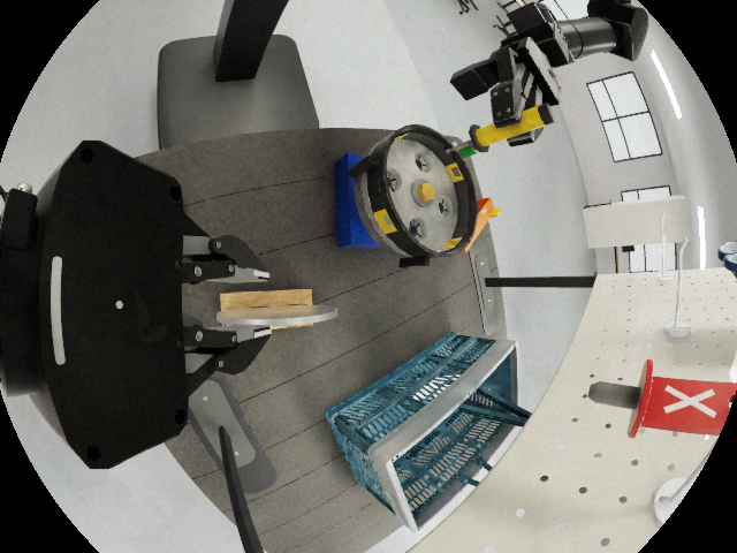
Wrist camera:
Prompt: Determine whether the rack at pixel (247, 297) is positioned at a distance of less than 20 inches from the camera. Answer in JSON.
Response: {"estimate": true}

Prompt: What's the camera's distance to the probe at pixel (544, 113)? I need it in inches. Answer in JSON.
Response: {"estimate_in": 6.3}

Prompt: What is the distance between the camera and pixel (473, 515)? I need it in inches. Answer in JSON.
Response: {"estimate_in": 4.1}

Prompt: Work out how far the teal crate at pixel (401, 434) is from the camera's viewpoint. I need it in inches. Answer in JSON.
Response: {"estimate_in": 10.5}

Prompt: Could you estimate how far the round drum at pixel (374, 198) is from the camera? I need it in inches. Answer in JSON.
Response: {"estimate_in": 9.6}

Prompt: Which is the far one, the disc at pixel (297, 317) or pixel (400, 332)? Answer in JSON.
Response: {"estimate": "pixel (400, 332)"}

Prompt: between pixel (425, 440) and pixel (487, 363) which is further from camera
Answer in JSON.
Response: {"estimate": "pixel (425, 440)"}

